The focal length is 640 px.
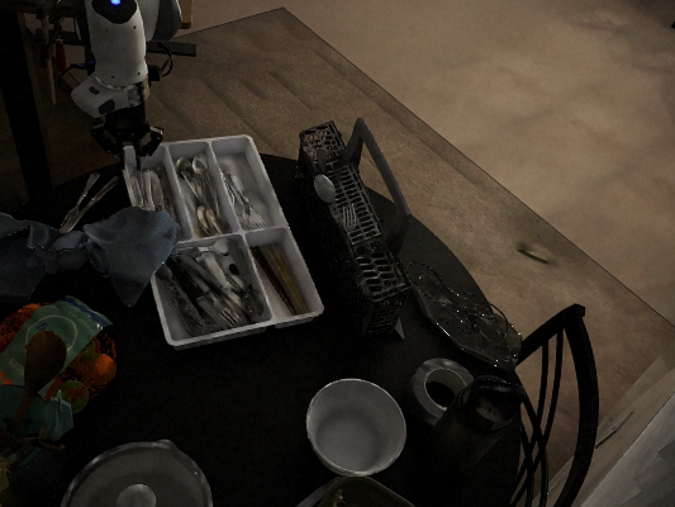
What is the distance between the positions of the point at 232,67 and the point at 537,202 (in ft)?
4.788

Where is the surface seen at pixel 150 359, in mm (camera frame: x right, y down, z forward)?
(-325, 183, 1115)

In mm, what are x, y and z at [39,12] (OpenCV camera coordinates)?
(-672, -545, 1455)

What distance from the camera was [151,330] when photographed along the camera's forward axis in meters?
1.151

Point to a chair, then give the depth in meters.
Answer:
(590, 408), 1.095 meters

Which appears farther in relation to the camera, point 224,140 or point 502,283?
point 502,283

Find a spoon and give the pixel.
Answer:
[205, 221]

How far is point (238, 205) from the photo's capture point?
137.5 cm

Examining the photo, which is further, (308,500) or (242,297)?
(242,297)

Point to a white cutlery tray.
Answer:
(217, 152)

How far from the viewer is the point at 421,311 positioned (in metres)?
1.293

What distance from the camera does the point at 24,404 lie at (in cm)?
88.2

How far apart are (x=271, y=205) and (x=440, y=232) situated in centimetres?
122.8

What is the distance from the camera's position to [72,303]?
1107mm

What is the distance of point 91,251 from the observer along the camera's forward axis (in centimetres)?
114.3

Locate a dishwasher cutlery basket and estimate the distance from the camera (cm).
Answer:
(326,223), 128.1 cm

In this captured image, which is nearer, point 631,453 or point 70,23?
point 631,453

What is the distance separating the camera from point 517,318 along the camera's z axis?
7.451 feet

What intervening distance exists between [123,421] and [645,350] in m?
1.916

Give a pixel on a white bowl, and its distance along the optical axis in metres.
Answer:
(355, 408), 1.109 metres

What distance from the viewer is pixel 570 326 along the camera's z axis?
48.37 inches

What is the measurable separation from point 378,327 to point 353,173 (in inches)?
12.30
